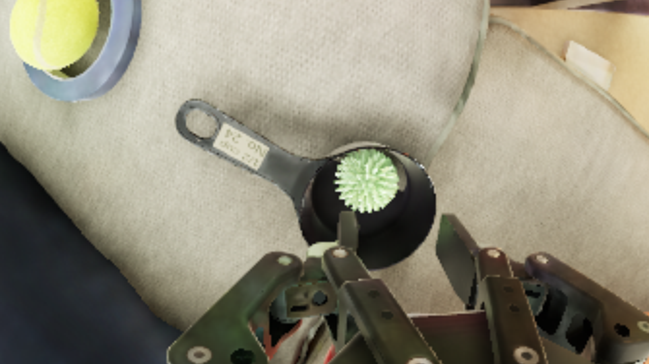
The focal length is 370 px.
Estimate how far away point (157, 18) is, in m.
0.198
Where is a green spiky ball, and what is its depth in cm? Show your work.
Pixel: (370, 173)
Edge pixels: (353, 209), (381, 153)
Size in the image = sqrt((381 - 353)**2 + (209 - 153)**2) = 63 px
Real size ~ 3.9 cm
Depth = focal length * real size / size in the image = 370 * 3.9 / 63 = 22.9 cm
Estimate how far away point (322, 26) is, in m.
0.195
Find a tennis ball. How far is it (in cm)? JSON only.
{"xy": [59, 18], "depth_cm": 15.7}
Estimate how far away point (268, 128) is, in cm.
22.5
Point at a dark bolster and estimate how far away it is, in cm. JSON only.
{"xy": [18, 287], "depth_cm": 16.4}
